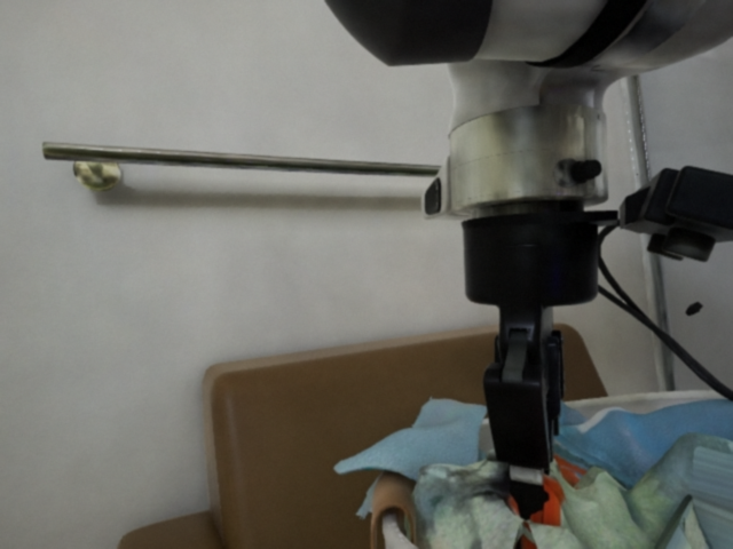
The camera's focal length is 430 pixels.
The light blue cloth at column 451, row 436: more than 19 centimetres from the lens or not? yep
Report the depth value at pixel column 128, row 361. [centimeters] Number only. 53.7
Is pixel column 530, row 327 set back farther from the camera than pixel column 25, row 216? nope
